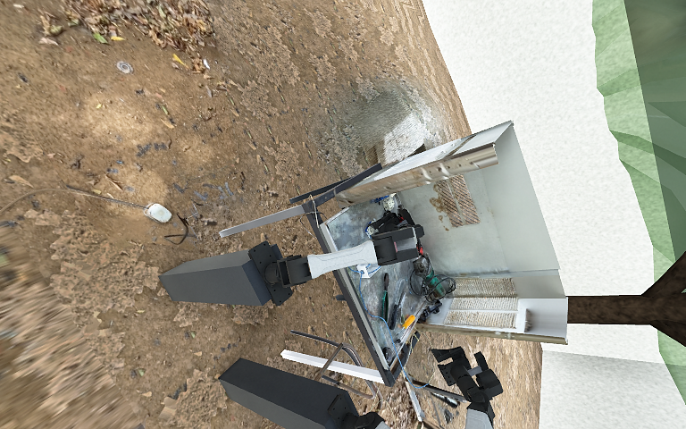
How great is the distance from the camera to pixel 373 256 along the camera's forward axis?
811 mm

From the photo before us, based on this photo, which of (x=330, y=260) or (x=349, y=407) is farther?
(x=349, y=407)

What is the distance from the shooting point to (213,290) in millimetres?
1024

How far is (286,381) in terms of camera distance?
1217 mm

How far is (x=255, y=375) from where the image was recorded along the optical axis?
134.4cm

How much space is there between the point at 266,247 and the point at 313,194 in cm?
101.5

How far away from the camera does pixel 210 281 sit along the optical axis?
100.2cm

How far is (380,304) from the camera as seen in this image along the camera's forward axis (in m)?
1.260

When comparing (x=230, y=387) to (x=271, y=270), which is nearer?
(x=271, y=270)

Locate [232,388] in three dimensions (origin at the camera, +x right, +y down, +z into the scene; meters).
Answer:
(-0.540, 0.851, 1.372)

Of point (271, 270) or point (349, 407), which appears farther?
point (349, 407)

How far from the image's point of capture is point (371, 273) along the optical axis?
3.952ft

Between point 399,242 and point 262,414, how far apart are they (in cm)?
105.7

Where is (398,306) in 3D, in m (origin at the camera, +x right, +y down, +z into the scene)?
(0.272, 0.445, 1.363)

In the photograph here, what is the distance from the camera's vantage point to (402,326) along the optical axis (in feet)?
4.457

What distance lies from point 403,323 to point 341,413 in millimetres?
513

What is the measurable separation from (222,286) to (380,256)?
0.554 metres
